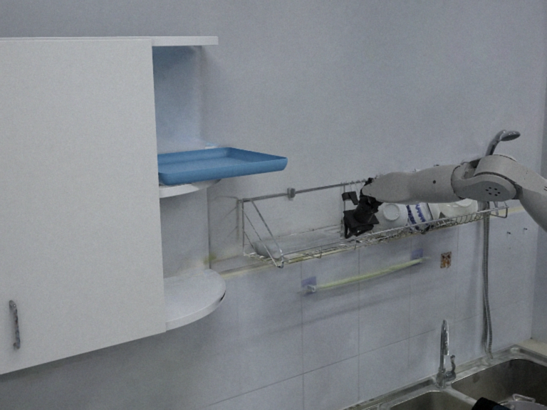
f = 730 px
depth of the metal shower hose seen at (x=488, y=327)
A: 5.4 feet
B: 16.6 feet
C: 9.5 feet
C
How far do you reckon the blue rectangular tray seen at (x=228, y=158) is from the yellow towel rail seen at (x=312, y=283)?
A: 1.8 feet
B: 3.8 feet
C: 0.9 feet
A
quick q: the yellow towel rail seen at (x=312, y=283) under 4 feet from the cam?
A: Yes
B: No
B
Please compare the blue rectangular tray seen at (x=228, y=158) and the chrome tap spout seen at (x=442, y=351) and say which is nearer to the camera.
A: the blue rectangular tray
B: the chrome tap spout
A
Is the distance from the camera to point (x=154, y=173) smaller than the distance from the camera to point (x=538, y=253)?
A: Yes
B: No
A
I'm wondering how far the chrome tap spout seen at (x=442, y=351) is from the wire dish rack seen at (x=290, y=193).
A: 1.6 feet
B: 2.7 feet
B
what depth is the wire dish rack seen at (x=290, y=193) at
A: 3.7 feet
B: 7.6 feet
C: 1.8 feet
B
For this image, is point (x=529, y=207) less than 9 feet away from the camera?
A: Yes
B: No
A
